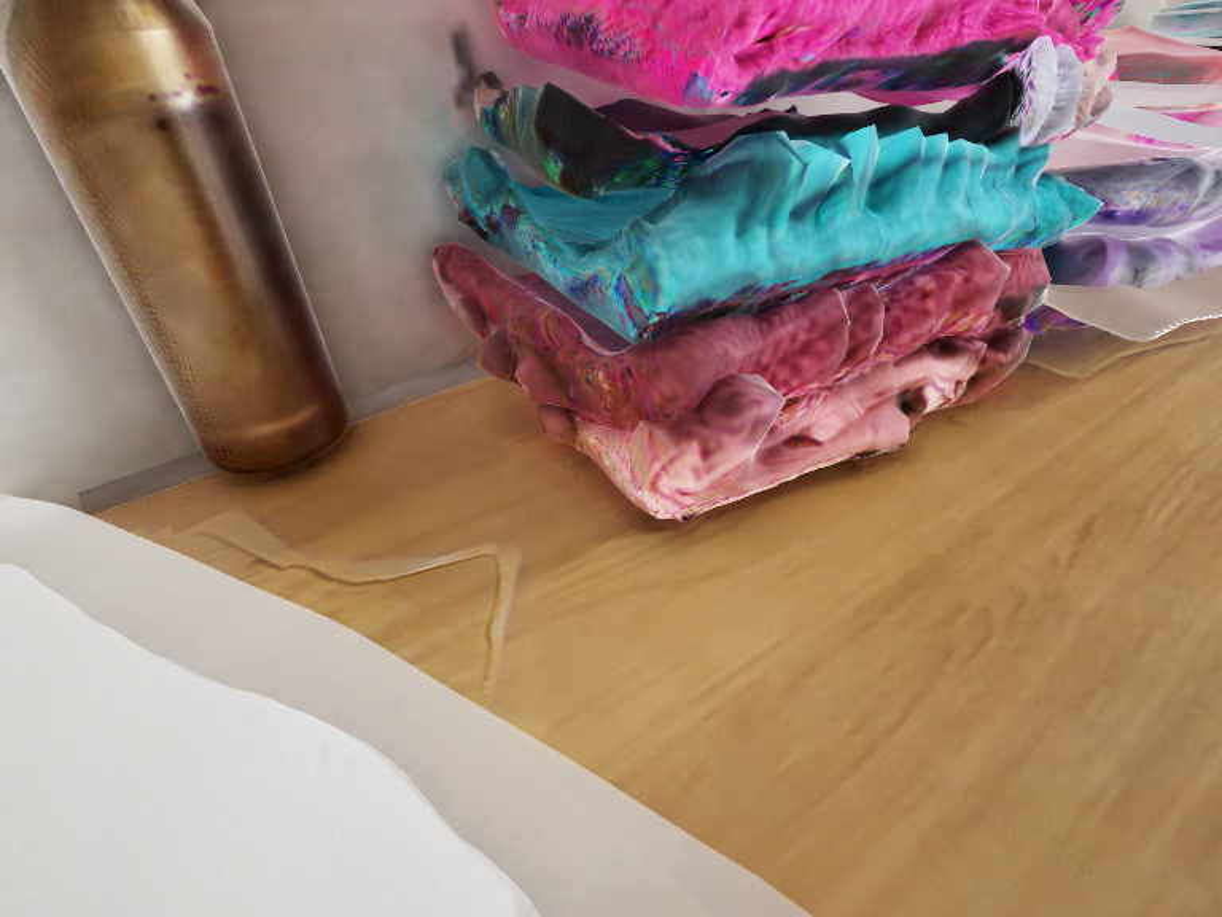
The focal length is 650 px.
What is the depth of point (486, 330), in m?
0.273
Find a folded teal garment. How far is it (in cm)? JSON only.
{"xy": [669, 250], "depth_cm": 17.7}
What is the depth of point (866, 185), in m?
0.196
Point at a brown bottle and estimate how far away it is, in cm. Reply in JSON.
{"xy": [221, 309], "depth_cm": 21.8}
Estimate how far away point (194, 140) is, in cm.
19.6
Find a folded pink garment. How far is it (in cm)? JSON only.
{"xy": [710, 449], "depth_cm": 18.6}
